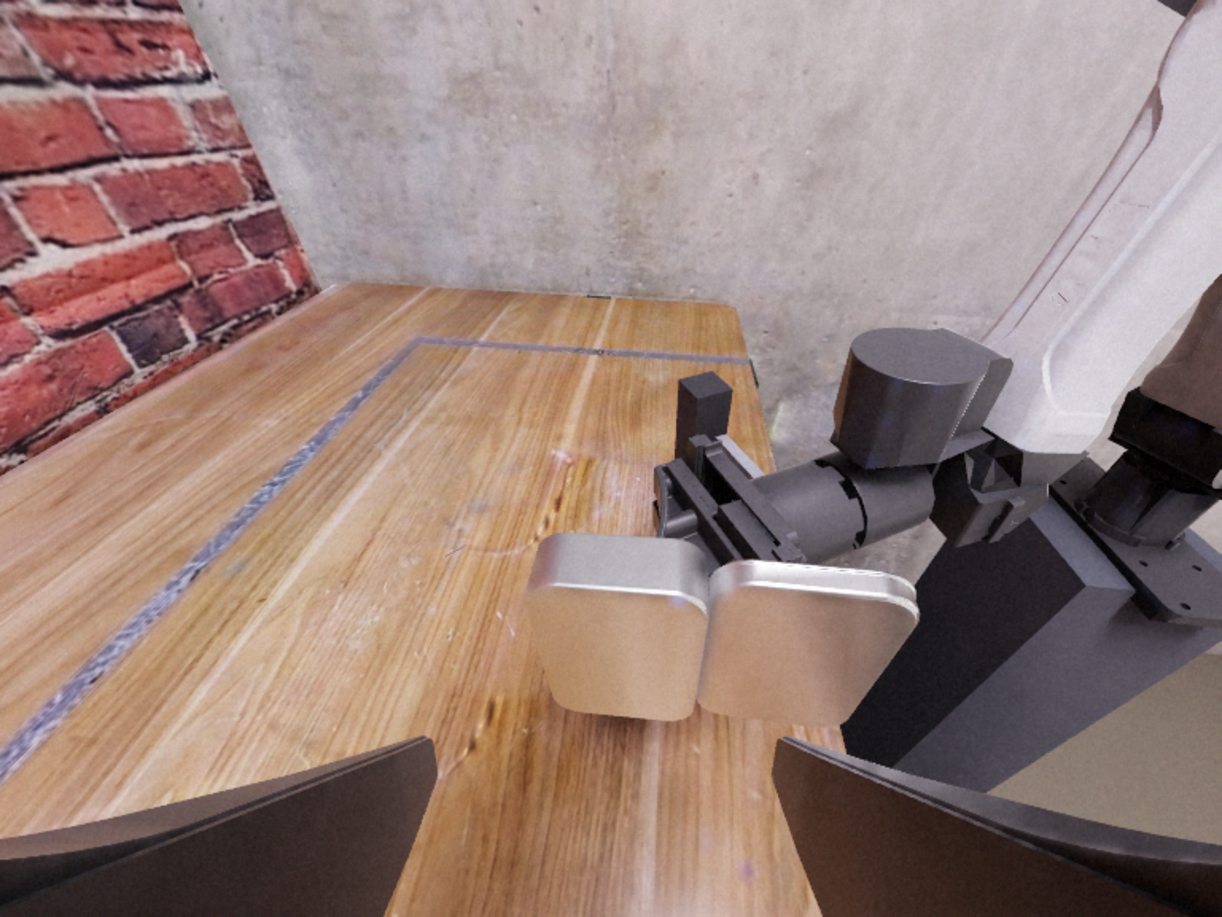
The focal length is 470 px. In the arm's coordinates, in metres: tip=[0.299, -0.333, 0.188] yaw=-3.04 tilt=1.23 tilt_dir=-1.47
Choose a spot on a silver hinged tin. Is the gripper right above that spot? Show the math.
Silver hinged tin: at (602, 626)
Going straight down, the gripper lands at: (600, 908)
Error right in the picture ≈ -0.002 m
Error up in the picture ≈ 0.041 m
Picture right, in the arm's axes = (cos(yaw), sin(yaw)) = (cos(-3.04), sin(-3.04)) = (-0.995, -0.101)
Picture up, in the arm's axes = (-sin(yaw), cos(yaw)) = (0.101, -0.995)
Move = error right × picture right + error up × picture up = -0.002 × (-0.995, -0.101) + 0.041 × (0.101, -0.995) = (0.006, -0.041) m
New position = tip + move = (0.299, -0.333) + (0.006, -0.041) = (0.305, -0.374) m
Length of the move = √(0.006² + (-0.041)²) = 0.041 m
Lined up (within 0.02 m)? 0.041 ≥ 0.02, so no
